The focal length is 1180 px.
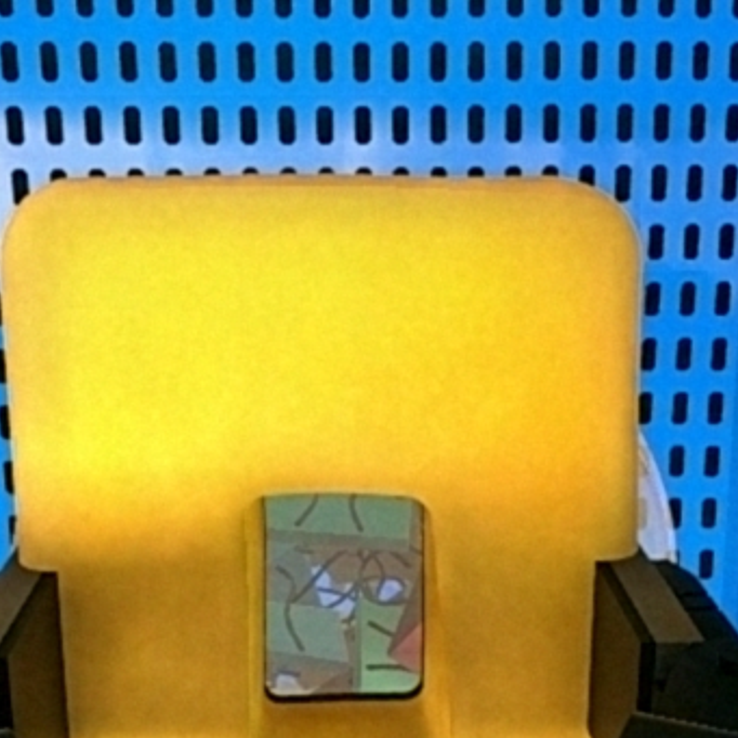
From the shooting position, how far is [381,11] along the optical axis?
228mm

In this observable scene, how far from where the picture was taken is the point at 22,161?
0.233 m

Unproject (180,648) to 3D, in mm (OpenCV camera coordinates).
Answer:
(-22, 33, 138)

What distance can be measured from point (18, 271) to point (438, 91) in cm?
12.4

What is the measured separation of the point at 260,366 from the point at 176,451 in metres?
0.014

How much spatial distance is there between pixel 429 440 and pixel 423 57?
0.391 ft

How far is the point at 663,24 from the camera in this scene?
9.04 inches

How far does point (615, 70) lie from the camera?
23.1 cm

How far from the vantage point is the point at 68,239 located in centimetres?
12.7

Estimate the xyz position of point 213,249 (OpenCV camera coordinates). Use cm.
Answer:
(-1.7, -1.3, 12.7)

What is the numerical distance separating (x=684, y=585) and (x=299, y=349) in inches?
2.13

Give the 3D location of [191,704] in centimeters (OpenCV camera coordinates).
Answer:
(-2.1, 4.0, 13.9)

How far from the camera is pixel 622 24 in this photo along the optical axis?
9.03 inches

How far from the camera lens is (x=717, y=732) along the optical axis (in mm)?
88

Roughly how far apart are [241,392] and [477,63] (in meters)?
0.220

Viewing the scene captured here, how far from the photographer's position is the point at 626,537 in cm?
13.7

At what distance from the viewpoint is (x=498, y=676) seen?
0.458 feet

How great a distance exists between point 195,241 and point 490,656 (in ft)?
0.195
